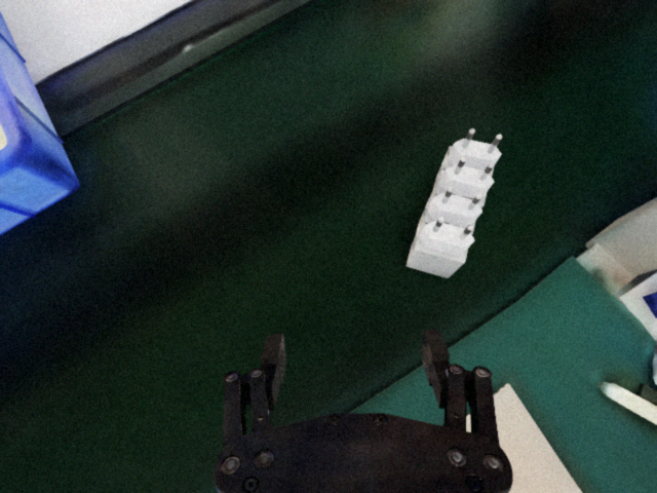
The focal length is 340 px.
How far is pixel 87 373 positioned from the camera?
289 mm

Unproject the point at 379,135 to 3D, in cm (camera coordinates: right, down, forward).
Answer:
(5.1, -11.2, 34.0)

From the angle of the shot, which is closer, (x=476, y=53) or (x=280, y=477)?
(x=280, y=477)

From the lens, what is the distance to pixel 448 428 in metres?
0.113

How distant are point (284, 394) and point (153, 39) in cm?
42.0

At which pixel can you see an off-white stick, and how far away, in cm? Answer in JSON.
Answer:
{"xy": [625, 401], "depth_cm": 23.5}

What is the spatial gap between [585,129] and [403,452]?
1.167ft

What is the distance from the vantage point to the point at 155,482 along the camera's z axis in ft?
0.847

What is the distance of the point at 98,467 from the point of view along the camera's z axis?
0.869 feet

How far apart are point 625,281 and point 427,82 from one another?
0.834ft

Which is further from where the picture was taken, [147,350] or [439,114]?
[439,114]

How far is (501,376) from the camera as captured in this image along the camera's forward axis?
25.0cm

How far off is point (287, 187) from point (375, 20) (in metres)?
0.232

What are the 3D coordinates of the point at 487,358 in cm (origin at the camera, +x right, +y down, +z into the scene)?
(11.9, 8.5, 25.5)

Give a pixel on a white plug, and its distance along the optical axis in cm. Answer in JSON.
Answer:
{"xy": [430, 251], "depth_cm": 24.7}

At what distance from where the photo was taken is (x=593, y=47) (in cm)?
35.2

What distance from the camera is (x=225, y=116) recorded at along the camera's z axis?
364 mm

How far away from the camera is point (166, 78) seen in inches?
15.04

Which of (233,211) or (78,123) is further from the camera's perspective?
(78,123)
